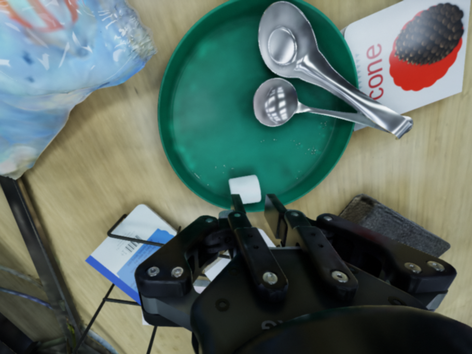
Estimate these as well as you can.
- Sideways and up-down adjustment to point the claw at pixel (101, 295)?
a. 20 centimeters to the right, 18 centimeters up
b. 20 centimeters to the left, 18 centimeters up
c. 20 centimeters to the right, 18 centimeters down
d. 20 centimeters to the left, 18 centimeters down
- d.
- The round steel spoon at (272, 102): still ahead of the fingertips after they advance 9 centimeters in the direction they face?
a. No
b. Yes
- a.
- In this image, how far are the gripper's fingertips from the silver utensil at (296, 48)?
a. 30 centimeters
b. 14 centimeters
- b.
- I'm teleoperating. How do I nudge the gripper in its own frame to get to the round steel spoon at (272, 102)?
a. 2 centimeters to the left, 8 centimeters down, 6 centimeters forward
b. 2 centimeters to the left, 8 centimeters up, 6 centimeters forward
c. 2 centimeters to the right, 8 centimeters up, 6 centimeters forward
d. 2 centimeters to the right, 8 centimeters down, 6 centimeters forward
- c.
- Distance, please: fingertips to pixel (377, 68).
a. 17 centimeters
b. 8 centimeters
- a.
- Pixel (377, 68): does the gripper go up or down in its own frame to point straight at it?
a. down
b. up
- b.
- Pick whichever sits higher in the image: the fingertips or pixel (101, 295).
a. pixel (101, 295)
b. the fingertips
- b.
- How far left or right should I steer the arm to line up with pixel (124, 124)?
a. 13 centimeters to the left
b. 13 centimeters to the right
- a.
